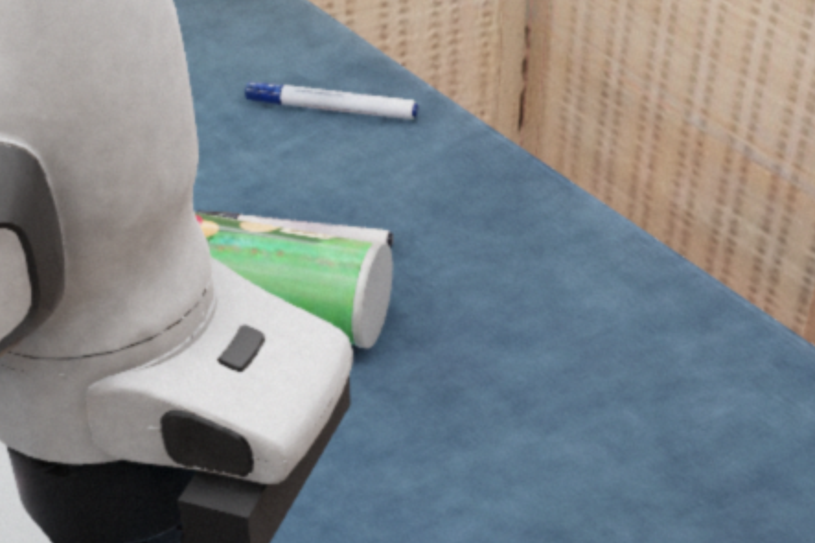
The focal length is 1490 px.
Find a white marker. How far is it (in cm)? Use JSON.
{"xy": [405, 105], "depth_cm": 119.0}
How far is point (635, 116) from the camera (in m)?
1.579
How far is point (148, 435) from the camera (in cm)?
48.7
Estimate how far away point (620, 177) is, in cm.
163.9
